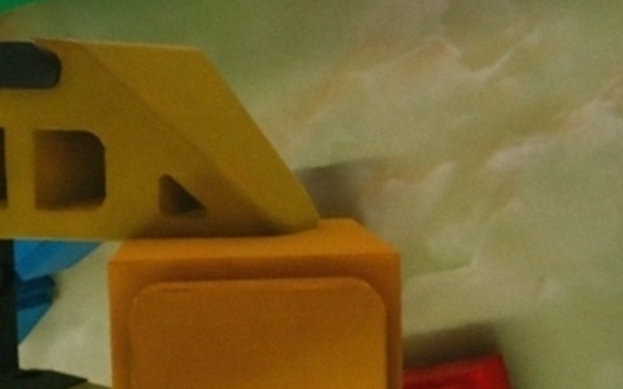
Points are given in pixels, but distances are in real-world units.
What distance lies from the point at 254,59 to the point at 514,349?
4.41 inches

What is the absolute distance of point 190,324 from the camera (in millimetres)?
106

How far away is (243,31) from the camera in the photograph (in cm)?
31.0

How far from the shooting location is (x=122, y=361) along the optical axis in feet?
0.361

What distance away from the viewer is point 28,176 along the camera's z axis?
129mm

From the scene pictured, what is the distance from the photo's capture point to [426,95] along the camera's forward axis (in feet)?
0.948

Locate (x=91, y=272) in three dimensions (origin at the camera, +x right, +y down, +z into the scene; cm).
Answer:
(-7.4, 2.6, 34.3)

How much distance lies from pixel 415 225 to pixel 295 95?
52 mm

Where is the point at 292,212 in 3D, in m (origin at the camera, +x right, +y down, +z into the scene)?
(-0.002, 0.002, 0.134)

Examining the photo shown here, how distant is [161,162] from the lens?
0.128 m

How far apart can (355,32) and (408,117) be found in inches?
1.13

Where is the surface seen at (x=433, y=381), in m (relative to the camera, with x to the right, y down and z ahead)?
(0.032, 0.049, 0.275)

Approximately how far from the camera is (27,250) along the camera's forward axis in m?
0.313

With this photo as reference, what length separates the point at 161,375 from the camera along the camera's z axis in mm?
106

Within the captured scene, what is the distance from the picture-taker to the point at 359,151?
0.299 meters
